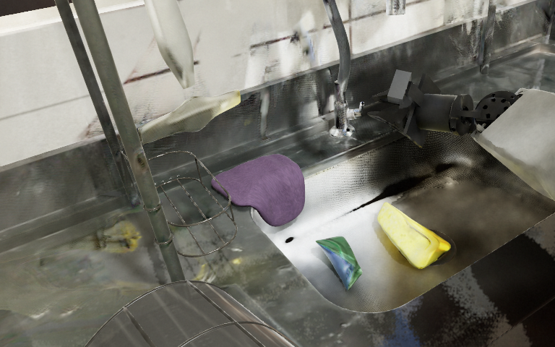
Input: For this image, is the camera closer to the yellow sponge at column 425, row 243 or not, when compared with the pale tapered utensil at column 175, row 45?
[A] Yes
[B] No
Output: [B] No
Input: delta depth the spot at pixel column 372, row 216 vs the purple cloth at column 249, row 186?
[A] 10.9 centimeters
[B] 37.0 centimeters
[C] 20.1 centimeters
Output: [A] 10.9 centimeters
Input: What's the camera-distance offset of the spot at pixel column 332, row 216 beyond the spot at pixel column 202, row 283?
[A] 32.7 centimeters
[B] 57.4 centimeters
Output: [A] 32.7 centimeters
